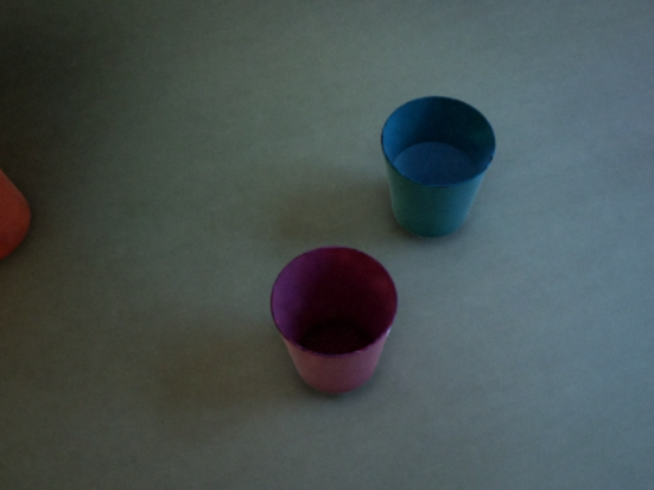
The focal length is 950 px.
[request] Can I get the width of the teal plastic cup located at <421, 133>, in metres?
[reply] approx. 0.071 m
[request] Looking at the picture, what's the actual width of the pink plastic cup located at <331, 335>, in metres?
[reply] approx. 0.075 m
